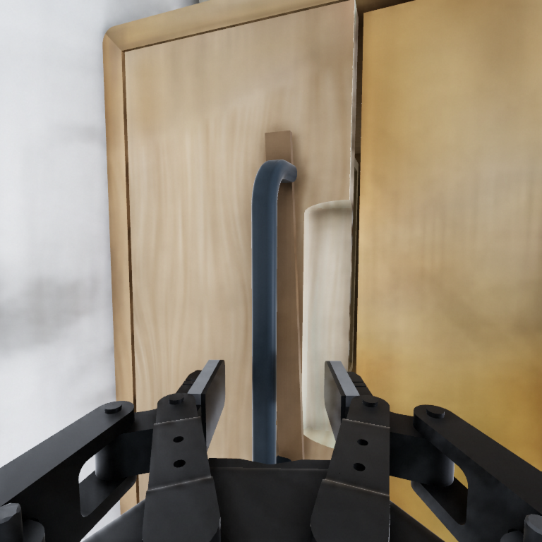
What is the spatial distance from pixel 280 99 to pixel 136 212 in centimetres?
10.9

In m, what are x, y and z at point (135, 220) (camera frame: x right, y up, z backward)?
(-0.085, 0.032, -0.204)

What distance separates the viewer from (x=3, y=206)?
6.06 inches

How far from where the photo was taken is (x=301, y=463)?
0.080m

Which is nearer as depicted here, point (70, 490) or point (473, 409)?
point (70, 490)

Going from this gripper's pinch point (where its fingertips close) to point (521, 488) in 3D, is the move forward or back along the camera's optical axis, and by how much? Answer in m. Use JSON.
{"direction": "back", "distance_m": 0.078}

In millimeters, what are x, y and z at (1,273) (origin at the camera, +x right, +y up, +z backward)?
(-128, -1, -154)

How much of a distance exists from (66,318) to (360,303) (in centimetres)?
16.4

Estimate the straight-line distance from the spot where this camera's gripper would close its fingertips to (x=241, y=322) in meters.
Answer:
0.047

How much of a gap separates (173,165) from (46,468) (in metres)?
0.158

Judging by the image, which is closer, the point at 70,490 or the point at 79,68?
the point at 70,490

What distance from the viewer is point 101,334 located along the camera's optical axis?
0.209 m

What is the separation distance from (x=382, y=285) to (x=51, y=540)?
0.145 meters

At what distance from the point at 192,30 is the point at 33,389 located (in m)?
0.211

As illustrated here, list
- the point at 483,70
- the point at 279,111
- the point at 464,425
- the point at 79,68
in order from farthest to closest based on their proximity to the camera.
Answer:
the point at 79,68 → the point at 279,111 → the point at 483,70 → the point at 464,425

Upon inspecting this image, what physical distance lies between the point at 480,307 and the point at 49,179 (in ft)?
0.732

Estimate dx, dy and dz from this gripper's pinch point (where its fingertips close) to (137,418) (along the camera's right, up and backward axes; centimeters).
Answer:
(-4.5, 0.3, 4.1)

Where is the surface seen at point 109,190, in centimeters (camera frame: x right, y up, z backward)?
(-10.4, 5.2, -20.9)

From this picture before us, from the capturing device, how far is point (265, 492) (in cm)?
6.9

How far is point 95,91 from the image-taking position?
0.198 m

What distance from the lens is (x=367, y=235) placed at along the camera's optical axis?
0.160 m

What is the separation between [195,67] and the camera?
18.1 cm

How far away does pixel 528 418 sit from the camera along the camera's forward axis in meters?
0.140

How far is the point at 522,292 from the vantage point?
13.7 centimetres

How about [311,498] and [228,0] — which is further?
[228,0]

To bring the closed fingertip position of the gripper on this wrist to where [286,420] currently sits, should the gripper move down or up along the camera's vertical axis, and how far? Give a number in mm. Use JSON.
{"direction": "down", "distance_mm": 29}

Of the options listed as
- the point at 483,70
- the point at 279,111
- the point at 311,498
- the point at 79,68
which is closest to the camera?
the point at 311,498
